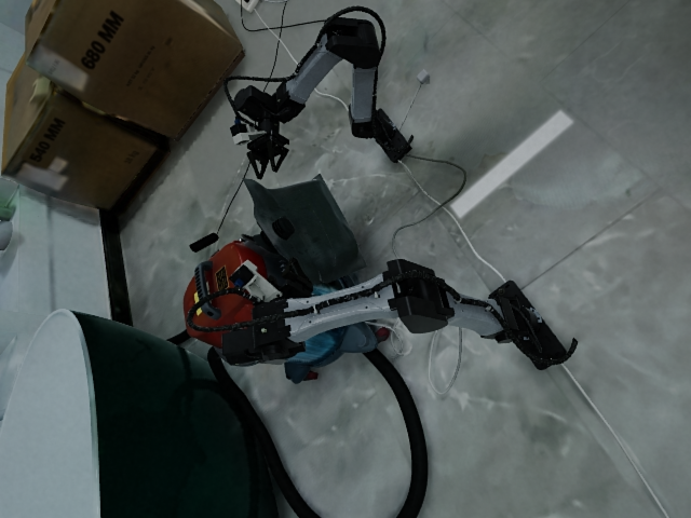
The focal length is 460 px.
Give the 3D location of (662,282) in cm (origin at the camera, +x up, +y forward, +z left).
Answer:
(-4.5, 89.0, -61.1)

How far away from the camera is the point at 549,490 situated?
36.30 inches

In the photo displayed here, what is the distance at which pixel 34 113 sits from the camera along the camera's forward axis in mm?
1974

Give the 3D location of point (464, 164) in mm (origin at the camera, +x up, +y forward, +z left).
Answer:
(251, 1229, -317)

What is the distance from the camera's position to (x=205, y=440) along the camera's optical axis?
3.845 feet

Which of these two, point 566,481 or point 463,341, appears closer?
point 566,481

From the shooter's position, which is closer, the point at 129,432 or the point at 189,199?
the point at 129,432

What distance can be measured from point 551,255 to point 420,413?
1.596 ft

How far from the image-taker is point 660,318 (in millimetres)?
878

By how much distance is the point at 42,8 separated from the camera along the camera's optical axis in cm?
181.3

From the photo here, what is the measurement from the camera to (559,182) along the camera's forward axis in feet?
3.479

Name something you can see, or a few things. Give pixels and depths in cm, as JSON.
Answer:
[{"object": "black vacuum hose", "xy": [411, 512], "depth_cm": 104.9}, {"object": "grey bent sheet", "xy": [311, 246], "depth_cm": 112.2}]

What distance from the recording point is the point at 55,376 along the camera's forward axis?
1.486 metres

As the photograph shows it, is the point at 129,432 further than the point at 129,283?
No

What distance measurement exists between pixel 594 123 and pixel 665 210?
10.14 inches

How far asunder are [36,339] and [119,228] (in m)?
1.133

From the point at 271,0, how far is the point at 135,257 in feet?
4.443

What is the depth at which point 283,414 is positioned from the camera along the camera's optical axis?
4.623 ft
